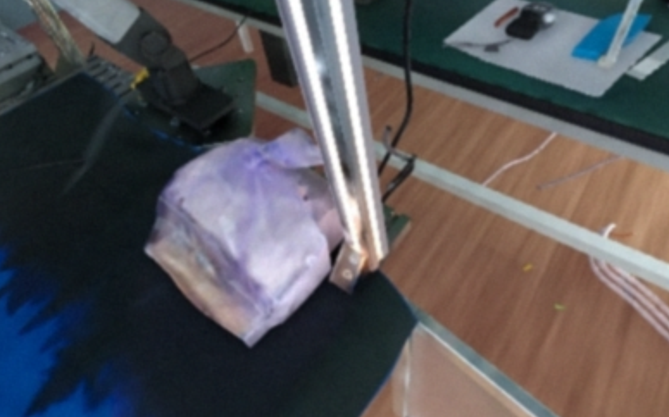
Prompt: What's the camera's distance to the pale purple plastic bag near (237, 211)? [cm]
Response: 41 centimeters

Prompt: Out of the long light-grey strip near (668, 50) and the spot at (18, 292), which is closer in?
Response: the spot at (18, 292)

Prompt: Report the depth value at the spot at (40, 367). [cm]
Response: 38 centimeters

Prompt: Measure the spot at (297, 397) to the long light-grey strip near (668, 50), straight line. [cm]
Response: 72 centimeters

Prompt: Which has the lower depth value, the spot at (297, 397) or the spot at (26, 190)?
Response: the spot at (297, 397)

